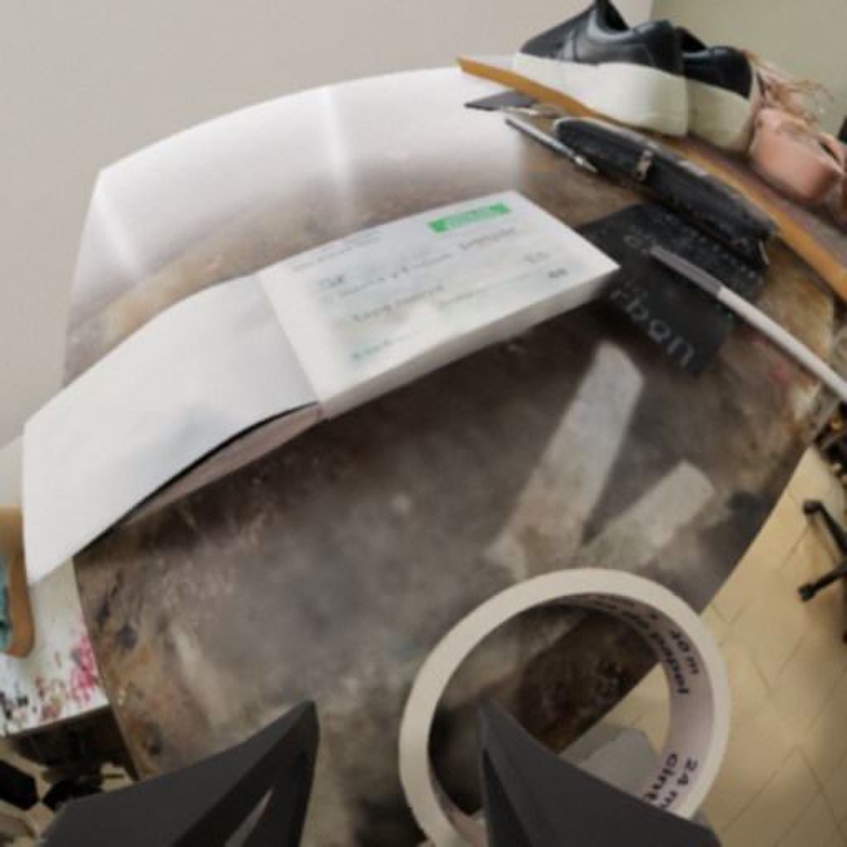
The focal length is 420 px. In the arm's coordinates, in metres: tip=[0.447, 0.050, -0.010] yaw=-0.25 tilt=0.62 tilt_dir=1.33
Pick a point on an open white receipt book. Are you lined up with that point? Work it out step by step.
Open white receipt book: pixel (364, 320)
Going straight down, the gripper lands at: (399, 710)
Offset right in the picture: about -0.017 m
Offset up in the picture: about 0.146 m
Picture right, in the arm's axes = (cos(yaw), sin(yaw)) = (cos(-0.25), sin(-0.25)) = (0.969, -0.247)
Picture up, in the arm's axes = (-sin(yaw), cos(yaw)) = (0.247, 0.969)
Move = offset right * picture right + offset up * picture up = -0.017 * (0.969, -0.247) + 0.146 * (0.247, 0.969) = (0.020, 0.146) m
New position = tip + move = (0.447, 0.050) + (0.020, 0.146) = (0.467, 0.196) m
Distance to move = sqrt(0.020^2 + 0.146^2) = 0.147 m
Lined up (within 0.02 m)? 0.147 >= 0.02, so no
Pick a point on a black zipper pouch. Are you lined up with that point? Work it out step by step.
Black zipper pouch: pixel (611, 149)
Going straight down, the gripper lands at: (399, 710)
Offset right in the picture: about 0.156 m
Offset up in the picture: about 0.337 m
Picture right, in the arm's axes = (cos(yaw), sin(yaw)) = (cos(-0.25), sin(-0.25)) = (0.969, -0.247)
Picture up, in the arm's axes = (-sin(yaw), cos(yaw)) = (0.247, 0.969)
Move = offset right * picture right + offset up * picture up = 0.156 * (0.969, -0.247) + 0.337 * (0.247, 0.969) = (0.234, 0.288) m
New position = tip + move = (0.447, 0.050) + (0.234, 0.288) = (0.681, 0.338) m
Distance to move = sqrt(0.234^2 + 0.288^2) = 0.371 m
Lined up (within 0.02 m)? 0.371 >= 0.02, so no
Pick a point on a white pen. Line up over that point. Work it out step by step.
White pen: pixel (738, 305)
Going straight down, the gripper lands at: (399, 710)
Offset right in the picture: about 0.191 m
Offset up in the picture: about 0.175 m
Picture right, in the arm's axes = (cos(yaw), sin(yaw)) = (cos(-0.25), sin(-0.25)) = (0.969, -0.247)
Picture up, in the arm's axes = (-sin(yaw), cos(yaw)) = (0.247, 0.969)
Move = offset right * picture right + offset up * picture up = 0.191 * (0.969, -0.247) + 0.175 * (0.247, 0.969) = (0.228, 0.122) m
New position = tip + move = (0.447, 0.050) + (0.228, 0.122) = (0.675, 0.172) m
Distance to move = sqrt(0.228^2 + 0.122^2) = 0.259 m
Lined up to begin with (within 0.02 m)? 0.259 >= 0.02, so no
